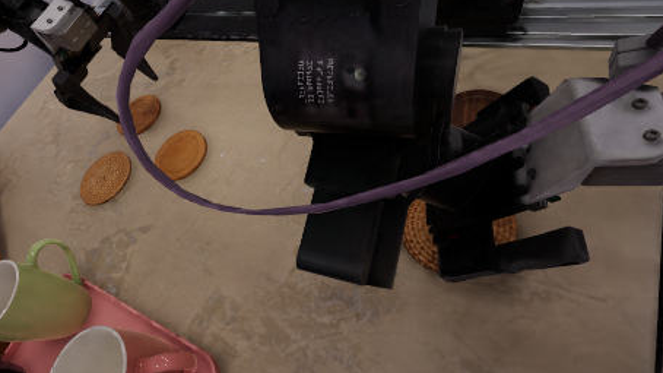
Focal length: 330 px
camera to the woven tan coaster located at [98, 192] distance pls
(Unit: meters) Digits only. 0.493
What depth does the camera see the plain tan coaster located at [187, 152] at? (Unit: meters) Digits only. 0.487
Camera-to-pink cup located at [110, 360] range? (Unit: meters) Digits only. 0.304
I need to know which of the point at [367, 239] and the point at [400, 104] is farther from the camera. point at [367, 239]
